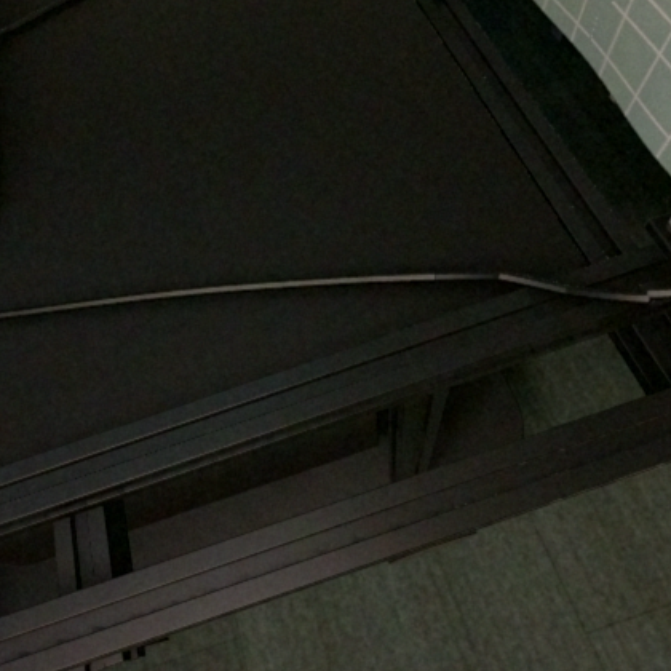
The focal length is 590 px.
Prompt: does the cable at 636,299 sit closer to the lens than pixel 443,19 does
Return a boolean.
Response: true

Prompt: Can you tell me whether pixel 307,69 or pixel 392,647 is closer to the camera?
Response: pixel 307,69

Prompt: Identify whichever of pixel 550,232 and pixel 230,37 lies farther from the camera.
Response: pixel 230,37

